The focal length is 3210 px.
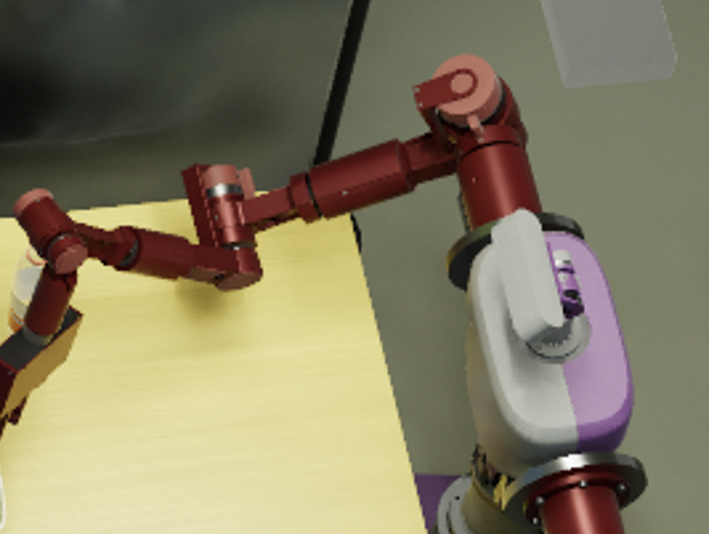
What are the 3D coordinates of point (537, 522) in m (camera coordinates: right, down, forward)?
(0.221, 0.307, 3.861)

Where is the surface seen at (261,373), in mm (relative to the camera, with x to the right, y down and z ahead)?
(-127, 145, 4375)

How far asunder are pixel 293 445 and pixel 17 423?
0.413 metres

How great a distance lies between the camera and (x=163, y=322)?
14.412 ft

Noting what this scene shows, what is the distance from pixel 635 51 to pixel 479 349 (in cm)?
162.2

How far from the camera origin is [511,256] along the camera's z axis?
370.3 cm

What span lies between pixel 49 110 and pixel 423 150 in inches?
26.89

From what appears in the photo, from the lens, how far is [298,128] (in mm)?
4992

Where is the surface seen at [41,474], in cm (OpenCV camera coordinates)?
(-41.7, 27.5, 425.1)

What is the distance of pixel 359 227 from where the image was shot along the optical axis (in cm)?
537.6

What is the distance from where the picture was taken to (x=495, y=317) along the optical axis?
12.624 feet

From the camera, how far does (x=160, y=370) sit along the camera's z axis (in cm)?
435.5

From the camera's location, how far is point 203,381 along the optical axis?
4356 mm

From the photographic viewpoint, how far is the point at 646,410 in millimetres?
5276

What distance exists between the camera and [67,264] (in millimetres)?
3910

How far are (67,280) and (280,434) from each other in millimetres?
517
